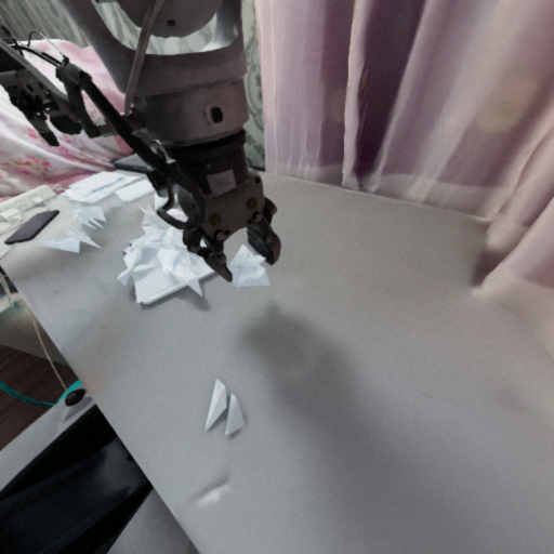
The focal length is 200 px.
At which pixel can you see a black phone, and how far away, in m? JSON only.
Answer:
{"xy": [44, 219], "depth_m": 0.584}

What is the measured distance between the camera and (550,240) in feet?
0.745

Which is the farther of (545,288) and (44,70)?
(44,70)

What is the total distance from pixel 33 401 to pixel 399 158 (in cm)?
147.5

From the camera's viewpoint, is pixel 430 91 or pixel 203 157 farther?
pixel 430 91

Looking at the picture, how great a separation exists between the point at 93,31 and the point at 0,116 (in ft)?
3.392

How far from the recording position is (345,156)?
48.3 cm

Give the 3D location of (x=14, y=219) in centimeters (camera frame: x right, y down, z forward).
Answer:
(-81.0, -17.9, 60.4)

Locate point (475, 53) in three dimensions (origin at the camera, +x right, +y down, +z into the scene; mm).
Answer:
(316, -356, 311)

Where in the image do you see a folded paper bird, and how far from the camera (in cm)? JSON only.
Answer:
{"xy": [241, 274], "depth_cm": 25.1}

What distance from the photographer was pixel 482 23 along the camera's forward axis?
0.292 m

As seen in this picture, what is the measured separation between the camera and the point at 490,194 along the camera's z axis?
1.363ft

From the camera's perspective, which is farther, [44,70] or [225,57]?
[44,70]

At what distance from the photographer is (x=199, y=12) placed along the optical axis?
9.7cm

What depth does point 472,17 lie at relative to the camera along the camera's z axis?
0.965ft

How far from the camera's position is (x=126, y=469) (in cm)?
55.1

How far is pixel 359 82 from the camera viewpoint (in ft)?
1.214

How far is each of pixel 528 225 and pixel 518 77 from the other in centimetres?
22.9

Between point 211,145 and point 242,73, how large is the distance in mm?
44

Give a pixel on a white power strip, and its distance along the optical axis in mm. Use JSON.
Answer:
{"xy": [14, 202], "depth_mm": 628}
